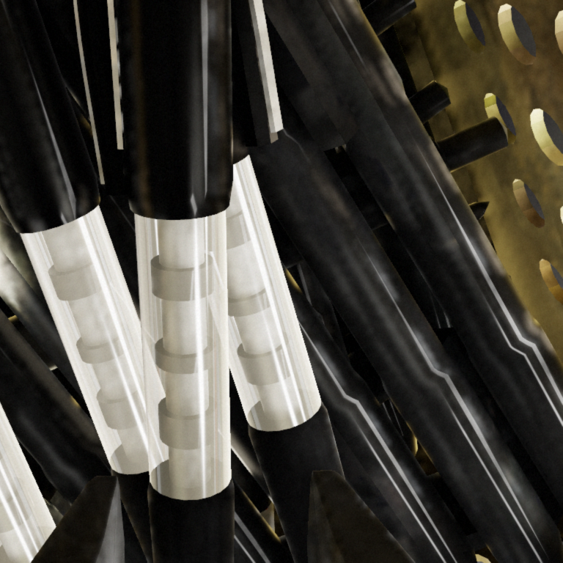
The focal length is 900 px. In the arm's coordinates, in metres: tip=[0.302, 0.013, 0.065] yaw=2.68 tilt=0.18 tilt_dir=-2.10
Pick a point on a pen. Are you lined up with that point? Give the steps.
Pen: at (476, 146)
Going straight down, the gripper lands at: (213, 476)
Offset right in the image ≈ 0.037 m
Offset up in the image ≈ 0.037 m
Image right, in the arm's axes = (cos(yaw), sin(yaw)) = (cos(2.68), sin(2.68)) = (-0.895, 0.445)
Image up, in the arm's axes = (-sin(yaw), cos(yaw)) = (-0.445, -0.895)
Move = offset right × image right + offset up × image up = 0.037 × (-0.895, 0.445) + 0.037 × (-0.445, -0.895) = (-0.050, -0.017) m
Target = tip + move = (0.302, 0.013) + (-0.050, -0.017) = (0.252, -0.004) m
Distance to move = √((-0.050)² + (-0.017)²) = 0.053 m
Lined up (within 0.02 m)? 0.053 ≥ 0.02, so no
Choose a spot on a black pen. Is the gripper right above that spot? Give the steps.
Black pen: at (374, 118)
Going straight down, the gripper lands at: (213, 476)
Offset right in the image ≈ 0.020 m
Offset up in the image ≈ 0.045 m
Image right, in the arm's axes = (cos(yaw), sin(yaw)) = (cos(2.68), sin(2.68)) = (-0.895, 0.445)
Image up, in the arm's axes = (-sin(yaw), cos(yaw)) = (-0.445, -0.895)
Move = offset right × image right + offset up × image up = 0.020 × (-0.895, 0.445) + 0.045 × (-0.445, -0.895) = (-0.038, -0.031) m
Target = tip + move = (0.302, 0.013) + (-0.038, -0.031) = (0.264, -0.018) m
Distance to move = √((-0.038)² + (-0.031)²) = 0.049 m
Lined up (within 0.02 m)? 0.049 ≥ 0.02, so no
